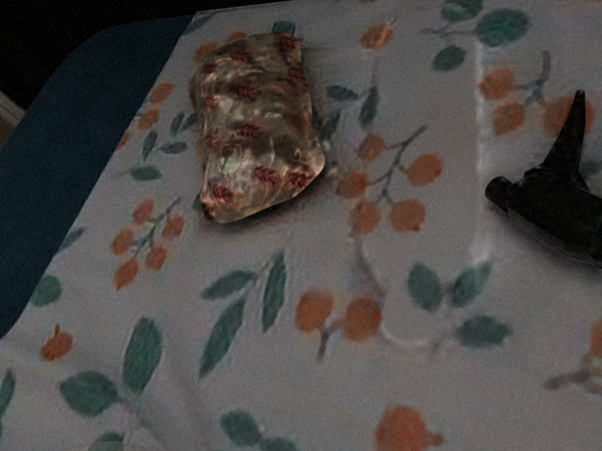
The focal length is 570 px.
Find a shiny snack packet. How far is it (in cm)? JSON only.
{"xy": [255, 154], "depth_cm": 35.2}
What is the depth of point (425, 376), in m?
0.267
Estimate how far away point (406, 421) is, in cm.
26.0
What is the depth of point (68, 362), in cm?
35.8
